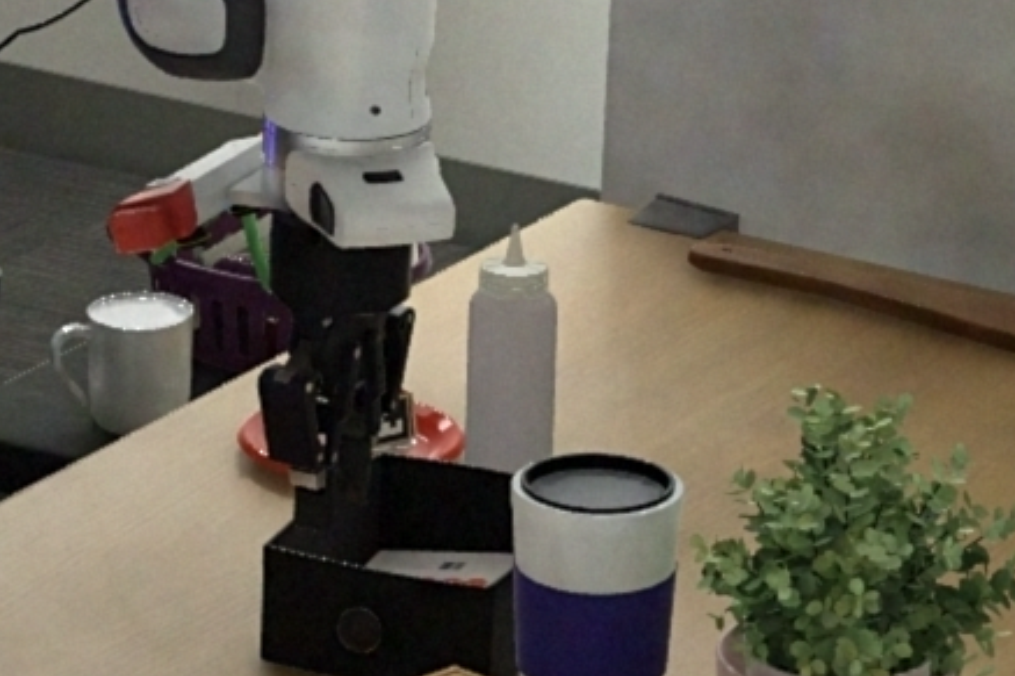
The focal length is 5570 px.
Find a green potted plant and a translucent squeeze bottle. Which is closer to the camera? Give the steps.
Green potted plant: pixel (821, 609), depth ~ 281.9 cm
Translucent squeeze bottle: pixel (521, 368), depth ~ 316.1 cm
Comparison: 281.9 < 316.1
Closer to the camera: green potted plant
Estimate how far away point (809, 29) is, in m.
3.73
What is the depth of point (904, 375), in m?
3.52
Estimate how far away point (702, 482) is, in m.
3.33
